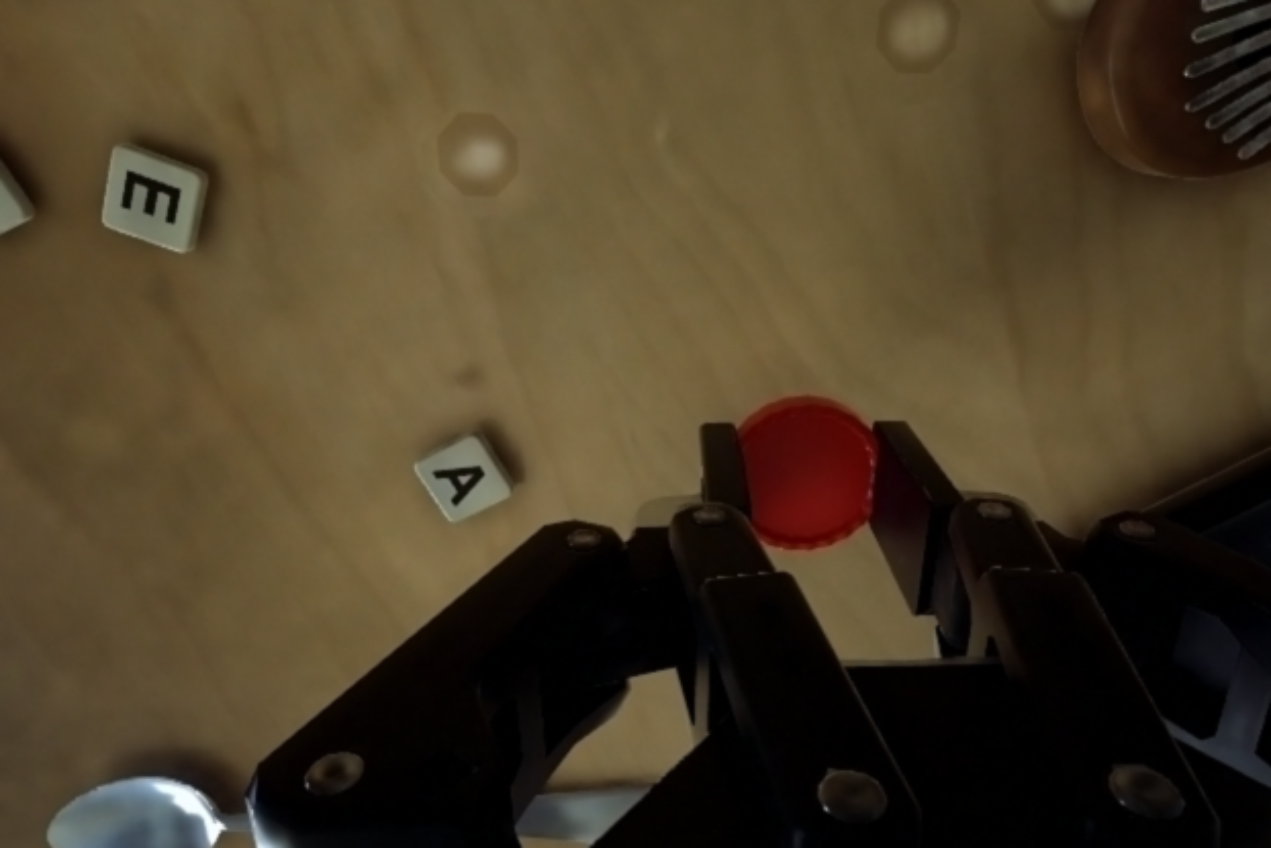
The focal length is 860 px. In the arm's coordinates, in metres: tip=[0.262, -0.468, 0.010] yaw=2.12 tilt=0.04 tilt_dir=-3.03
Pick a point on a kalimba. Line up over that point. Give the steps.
Kalimba: pixel (1175, 97)
Spot straight below the gripper: (770, 396)
Error right in the image ≈ 0.079 m
Error up in the image ≈ 0.070 m
Image right, in the arm's axes = (cos(yaw), sin(yaw)) = (cos(2.12), sin(2.12)) = (-0.522, 0.853)
Image up, in the arm's axes = (-sin(yaw), cos(yaw)) = (-0.853, -0.522)
Move = error right × image right + error up × image up = 0.079 × (-0.522, 0.853) + 0.070 × (-0.853, -0.522) = (-0.101, 0.031) m
New position = tip + move = (0.262, -0.468) + (-0.101, 0.031) = (0.161, -0.437) m
Length of the move = √((-0.101)² + 0.031²) = 0.106 m
Lined up to begin with (within 0.02 m)? 0.106 ≥ 0.02, so no
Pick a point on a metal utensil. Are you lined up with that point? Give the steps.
Metal utensil: pixel (150, 818)
Spot straight below the gripper: (770, 396)
Error right in the image ≈ -0.174 m
Error up in the image ≈ -0.126 m
Image right, in the arm's axes = (cos(yaw), sin(yaw)) = (cos(2.12), sin(2.12)) = (-0.522, 0.853)
Image up, in the arm's axes = (-sin(yaw), cos(yaw)) = (-0.853, -0.522)
Move = error right × image right + error up × image up = -0.174 × (-0.522, 0.853) + (-0.126) × (-0.853, -0.522) = (0.198, -0.083) m
New position = tip + move = (0.262, -0.468) + (0.198, -0.083) = (0.460, -0.551) m
Length of the move = √(0.198² + (-0.083)²) = 0.215 m
Lined up (within 0.02 m)? 0.215 ≥ 0.02, so no
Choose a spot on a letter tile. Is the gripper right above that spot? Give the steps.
Letter tile: pixel (473, 481)
Spot straight below the gripper: (770, 396)
Error right in the image ≈ -0.073 m
Error up in the image ≈ -0.020 m
Image right, in the arm's axes = (cos(yaw), sin(yaw)) = (cos(2.12), sin(2.12)) = (-0.522, 0.853)
Image up, in the arm's axes = (-sin(yaw), cos(yaw)) = (-0.853, -0.522)
Move = error right × image right + error up × image up = -0.073 × (-0.522, 0.853) + (-0.020) × (-0.853, -0.522) = (0.055, -0.052) m
New position = tip + move = (0.262, -0.468) + (0.055, -0.052) = (0.317, -0.520) m
Length of the move = √(0.055² + (-0.052)²) = 0.076 m
Lined up (within 0.02 m)? 0.076 ≥ 0.02, so no
